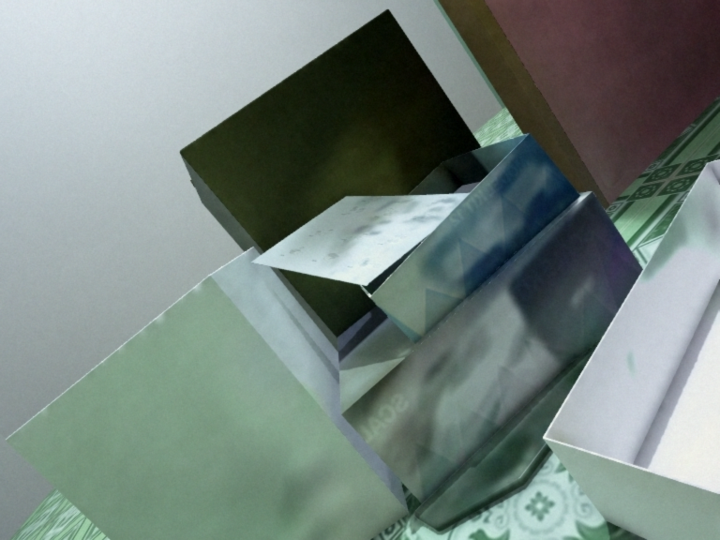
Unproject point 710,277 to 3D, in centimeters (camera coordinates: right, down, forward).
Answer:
(29.8, 0.6, 33.6)

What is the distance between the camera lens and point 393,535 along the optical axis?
349 millimetres

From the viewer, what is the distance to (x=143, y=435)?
33.2cm

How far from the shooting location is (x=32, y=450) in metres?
0.331

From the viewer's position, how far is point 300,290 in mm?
510

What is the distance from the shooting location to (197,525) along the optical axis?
351 millimetres

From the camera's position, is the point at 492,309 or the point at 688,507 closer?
the point at 688,507

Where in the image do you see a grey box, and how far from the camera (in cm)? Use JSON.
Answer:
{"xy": [389, 382], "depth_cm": 33.8}

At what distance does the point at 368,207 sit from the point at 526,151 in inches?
6.95

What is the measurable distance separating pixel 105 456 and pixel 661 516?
393 mm

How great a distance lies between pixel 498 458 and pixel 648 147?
1.797 ft

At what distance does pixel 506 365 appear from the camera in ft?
1.180

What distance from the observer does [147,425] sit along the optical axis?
330 mm

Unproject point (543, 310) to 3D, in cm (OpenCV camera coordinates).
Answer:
(16.9, 3.8, 36.4)

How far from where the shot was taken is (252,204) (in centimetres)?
49.3

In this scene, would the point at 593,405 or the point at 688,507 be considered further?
the point at 593,405

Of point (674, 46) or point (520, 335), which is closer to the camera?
point (520, 335)

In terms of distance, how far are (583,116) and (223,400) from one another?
596 millimetres

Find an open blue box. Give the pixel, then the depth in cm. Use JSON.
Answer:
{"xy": [490, 218], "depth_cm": 35.8}
